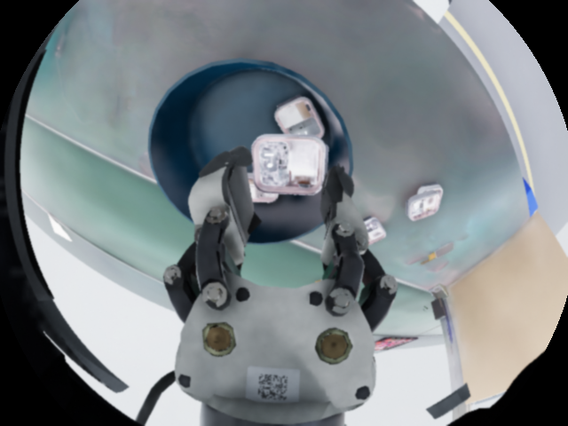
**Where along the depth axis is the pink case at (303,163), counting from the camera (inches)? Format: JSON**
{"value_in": 4.8}

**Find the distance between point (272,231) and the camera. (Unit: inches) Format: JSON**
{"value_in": 8.8}

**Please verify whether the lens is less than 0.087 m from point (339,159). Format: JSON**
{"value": false}

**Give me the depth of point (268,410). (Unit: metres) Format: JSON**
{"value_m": 0.040}

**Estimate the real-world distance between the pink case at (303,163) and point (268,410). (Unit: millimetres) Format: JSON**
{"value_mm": 122}

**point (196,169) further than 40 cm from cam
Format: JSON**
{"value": false}

